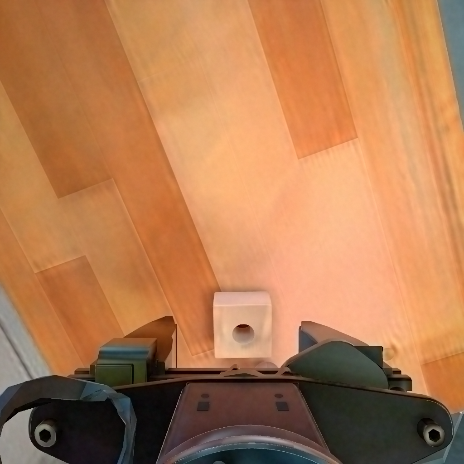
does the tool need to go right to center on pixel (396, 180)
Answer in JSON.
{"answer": true}
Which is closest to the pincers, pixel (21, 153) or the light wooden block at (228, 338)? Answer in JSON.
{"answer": "light wooden block at (228, 338)"}
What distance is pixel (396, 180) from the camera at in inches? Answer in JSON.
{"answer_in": 7.4}
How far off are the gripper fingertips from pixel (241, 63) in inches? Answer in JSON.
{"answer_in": 5.1}
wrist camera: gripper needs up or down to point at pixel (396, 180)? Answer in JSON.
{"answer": "up"}
